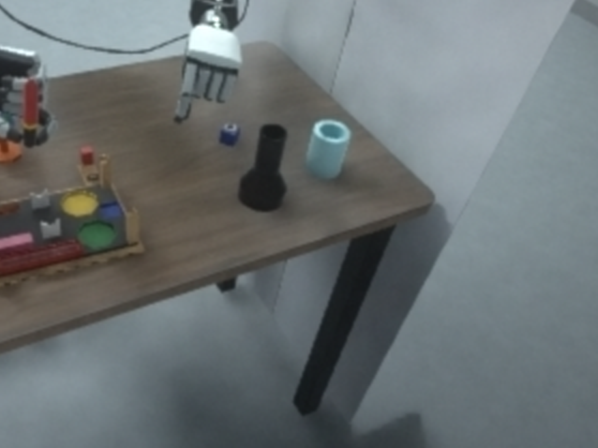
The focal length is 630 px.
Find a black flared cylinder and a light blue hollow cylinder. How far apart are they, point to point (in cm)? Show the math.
Black flared cylinder: at (266, 178), depth ≈ 101.0 cm
Light blue hollow cylinder: at (326, 155), depth ≈ 107.7 cm
Gap in the image plane ≈ 12.0 cm
Depth gap = 107.7 - 101.0 = 6.7 cm
Total distance = sqrt(gap in the image plane^2 + depth gap^2) = sqrt(12.0^2 + 6.7^2) = 13.7 cm
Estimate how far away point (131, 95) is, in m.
1.238
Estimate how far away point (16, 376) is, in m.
1.643
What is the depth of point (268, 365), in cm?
173.7
